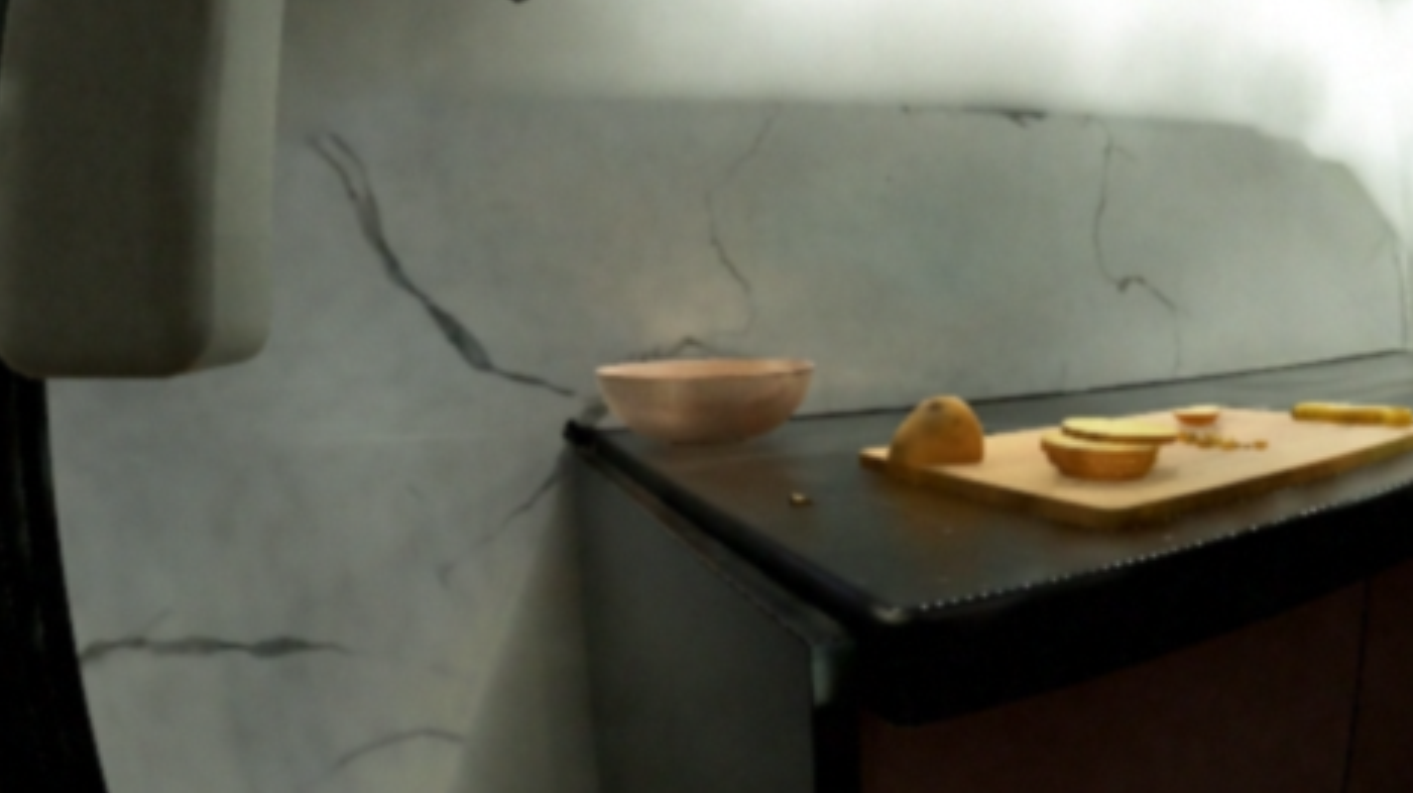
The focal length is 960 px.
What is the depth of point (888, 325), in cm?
91.6
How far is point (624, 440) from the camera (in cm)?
75.1
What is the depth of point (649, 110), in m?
0.842
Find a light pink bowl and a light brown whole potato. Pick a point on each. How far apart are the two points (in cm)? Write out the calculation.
Light pink bowl: pixel (676, 413), depth: about 66.7 cm
Light brown whole potato: pixel (942, 425), depth: about 52.5 cm
Difference across the image: about 17.0 cm
Depth difference = 66.7 - 52.5 = 14.2 cm
Distance = sqrt(difference across the image^2 + depth difference^2) = sqrt(17.0^2 + 14.2^2) = 22.2 cm
